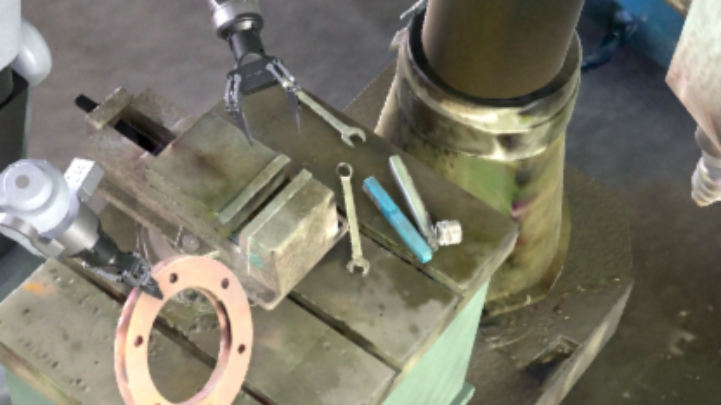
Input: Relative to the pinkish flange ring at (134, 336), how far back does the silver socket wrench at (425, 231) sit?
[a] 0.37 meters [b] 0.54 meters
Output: a
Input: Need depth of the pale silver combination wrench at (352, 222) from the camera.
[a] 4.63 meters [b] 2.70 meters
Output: b
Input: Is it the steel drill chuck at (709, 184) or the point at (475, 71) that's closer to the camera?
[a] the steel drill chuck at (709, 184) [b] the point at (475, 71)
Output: a
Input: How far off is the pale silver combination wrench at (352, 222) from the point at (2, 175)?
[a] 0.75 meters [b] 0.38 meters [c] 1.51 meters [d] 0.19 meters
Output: a
